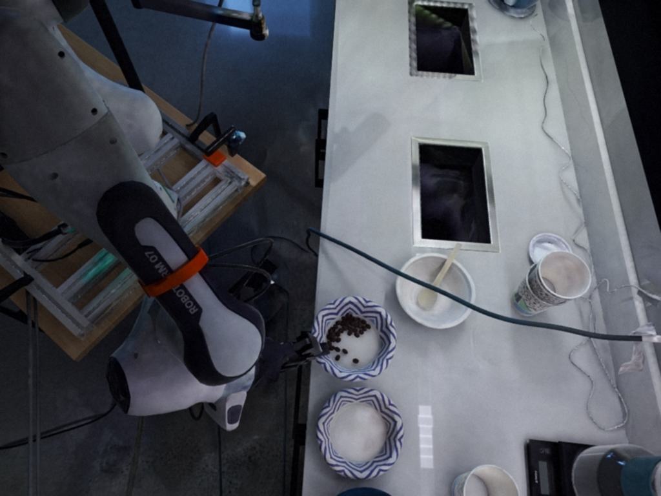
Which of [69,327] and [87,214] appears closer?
[87,214]

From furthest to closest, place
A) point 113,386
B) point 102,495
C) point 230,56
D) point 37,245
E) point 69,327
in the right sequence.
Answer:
point 230,56, point 102,495, point 37,245, point 69,327, point 113,386

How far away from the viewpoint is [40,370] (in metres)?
1.699

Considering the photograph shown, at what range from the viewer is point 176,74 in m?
2.303

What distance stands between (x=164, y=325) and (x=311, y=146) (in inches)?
67.16

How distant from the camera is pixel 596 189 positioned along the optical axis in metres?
1.018

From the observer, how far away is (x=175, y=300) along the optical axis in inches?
18.52

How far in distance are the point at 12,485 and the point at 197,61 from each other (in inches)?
75.58

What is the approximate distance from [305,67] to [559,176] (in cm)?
159.8

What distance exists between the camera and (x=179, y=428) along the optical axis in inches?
64.49

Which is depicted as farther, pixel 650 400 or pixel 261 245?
pixel 261 245

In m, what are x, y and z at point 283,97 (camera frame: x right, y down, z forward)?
(-0.225, -0.721, 2.271)

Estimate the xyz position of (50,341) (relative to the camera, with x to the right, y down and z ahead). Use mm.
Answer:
(-1033, 346, 1742)

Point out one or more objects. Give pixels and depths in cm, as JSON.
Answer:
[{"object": "patterned paper bowl", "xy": [355, 436], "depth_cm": 84.6}, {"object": "black scale", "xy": [552, 456], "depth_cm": 83.3}]

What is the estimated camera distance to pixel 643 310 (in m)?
0.863

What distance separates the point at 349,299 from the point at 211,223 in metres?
0.451

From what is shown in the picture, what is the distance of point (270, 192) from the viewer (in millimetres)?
2049

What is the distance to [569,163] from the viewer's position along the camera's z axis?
1.115m
